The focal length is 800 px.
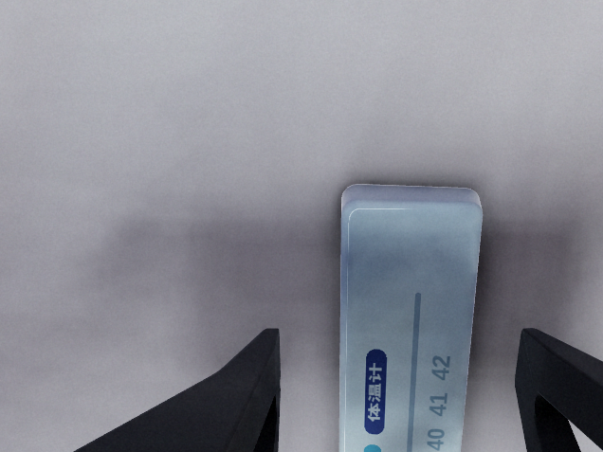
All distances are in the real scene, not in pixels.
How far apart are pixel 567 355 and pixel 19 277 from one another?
0.393 ft

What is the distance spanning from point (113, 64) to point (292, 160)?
0.041 metres

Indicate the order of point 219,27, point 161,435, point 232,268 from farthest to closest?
point 232,268 > point 219,27 > point 161,435

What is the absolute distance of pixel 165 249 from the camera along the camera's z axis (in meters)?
0.179

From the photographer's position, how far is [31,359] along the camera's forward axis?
193 millimetres

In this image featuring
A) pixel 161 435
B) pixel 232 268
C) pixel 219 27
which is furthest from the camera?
pixel 232 268

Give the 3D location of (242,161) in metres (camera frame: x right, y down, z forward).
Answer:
(-0.012, -0.014, 0.169)

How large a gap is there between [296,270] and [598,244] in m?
0.067

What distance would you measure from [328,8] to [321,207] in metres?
0.042

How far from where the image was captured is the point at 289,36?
15.7cm

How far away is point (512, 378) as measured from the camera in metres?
0.191

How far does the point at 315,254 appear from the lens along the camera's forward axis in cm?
17.8

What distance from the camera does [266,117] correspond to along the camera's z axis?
164 mm

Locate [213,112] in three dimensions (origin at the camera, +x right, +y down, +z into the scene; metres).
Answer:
(-0.018, -0.023, 0.164)

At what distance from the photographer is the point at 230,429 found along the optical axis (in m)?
0.100

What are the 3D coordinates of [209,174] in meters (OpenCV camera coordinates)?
(-0.020, -0.011, 0.170)

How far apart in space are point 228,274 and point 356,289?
0.031 meters

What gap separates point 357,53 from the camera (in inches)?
6.21

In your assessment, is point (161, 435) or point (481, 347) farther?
point (481, 347)

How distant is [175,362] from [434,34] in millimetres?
97

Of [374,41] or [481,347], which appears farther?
[481,347]

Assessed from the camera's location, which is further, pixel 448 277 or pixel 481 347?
pixel 481 347

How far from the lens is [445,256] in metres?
0.165
